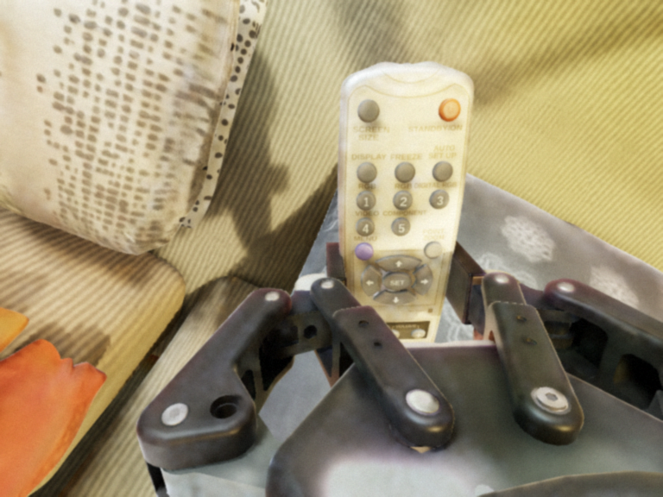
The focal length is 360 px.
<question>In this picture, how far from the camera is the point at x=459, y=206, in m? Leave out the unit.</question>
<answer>0.138</answer>
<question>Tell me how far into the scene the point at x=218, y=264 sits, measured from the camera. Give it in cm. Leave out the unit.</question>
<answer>45.9</answer>
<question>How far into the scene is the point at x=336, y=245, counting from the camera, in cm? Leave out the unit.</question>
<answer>15.7</answer>
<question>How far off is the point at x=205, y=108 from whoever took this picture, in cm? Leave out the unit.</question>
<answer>25.8</answer>
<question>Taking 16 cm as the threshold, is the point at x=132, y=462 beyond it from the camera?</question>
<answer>Yes.</answer>
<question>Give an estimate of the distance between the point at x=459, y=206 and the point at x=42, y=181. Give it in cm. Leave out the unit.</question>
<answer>28.7</answer>
